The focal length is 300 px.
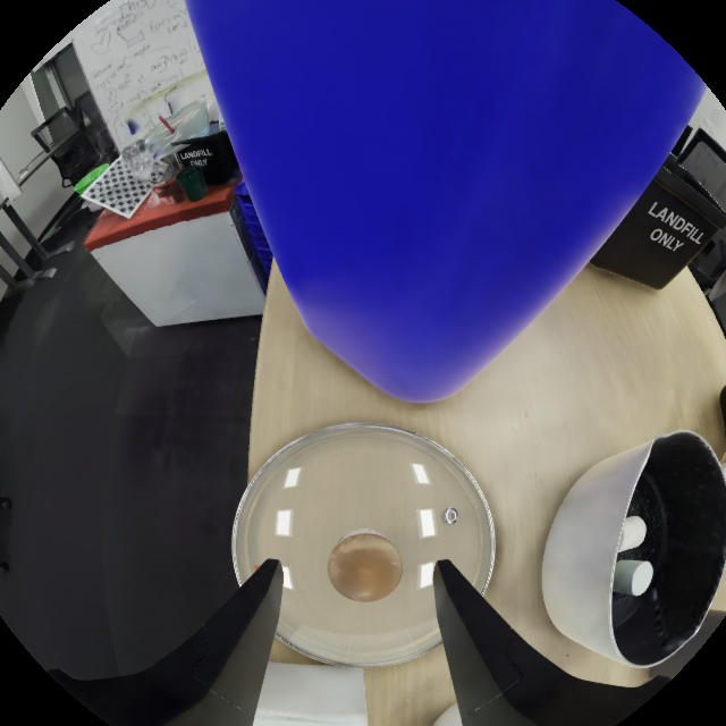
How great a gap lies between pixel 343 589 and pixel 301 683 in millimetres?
90

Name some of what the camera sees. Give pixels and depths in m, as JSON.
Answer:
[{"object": "marshmallow", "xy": [624, 581], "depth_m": 0.124}, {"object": "dark green cup", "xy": [195, 183], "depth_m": 0.585}]

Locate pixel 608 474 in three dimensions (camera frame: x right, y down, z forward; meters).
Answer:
(0.159, 0.072, 0.143)

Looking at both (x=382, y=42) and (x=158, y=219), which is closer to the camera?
(x=382, y=42)

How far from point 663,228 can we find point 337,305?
1.202 ft

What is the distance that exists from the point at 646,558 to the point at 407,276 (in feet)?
1.02

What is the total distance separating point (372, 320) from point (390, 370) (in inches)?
1.61

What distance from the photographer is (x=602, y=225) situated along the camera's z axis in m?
0.05

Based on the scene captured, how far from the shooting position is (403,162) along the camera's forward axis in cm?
5.9

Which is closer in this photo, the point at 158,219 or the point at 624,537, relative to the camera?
the point at 624,537

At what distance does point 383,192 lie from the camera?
0.230ft

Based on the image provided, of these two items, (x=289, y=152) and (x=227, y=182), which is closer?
(x=289, y=152)

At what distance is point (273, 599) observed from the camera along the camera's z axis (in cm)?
6.9

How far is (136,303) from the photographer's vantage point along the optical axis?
951 mm

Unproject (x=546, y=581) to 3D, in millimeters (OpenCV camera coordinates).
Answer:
(124, 148, 143)

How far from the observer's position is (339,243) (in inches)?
4.03

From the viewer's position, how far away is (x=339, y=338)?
0.18 metres

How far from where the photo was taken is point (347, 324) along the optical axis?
15.6 centimetres
